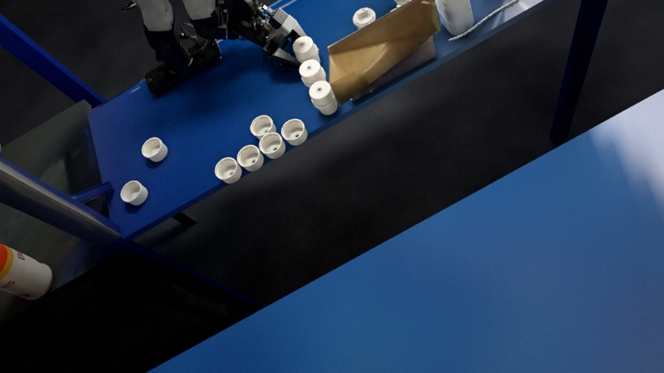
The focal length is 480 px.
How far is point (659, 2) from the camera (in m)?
1.700
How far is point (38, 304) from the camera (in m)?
1.065
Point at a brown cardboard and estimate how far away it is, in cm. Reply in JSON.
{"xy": [384, 54], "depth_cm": 91.5}
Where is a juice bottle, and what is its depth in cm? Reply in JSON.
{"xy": [19, 274], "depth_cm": 96.8}
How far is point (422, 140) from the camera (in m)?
1.742
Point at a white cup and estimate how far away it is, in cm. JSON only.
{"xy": [157, 151], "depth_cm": 110.5}
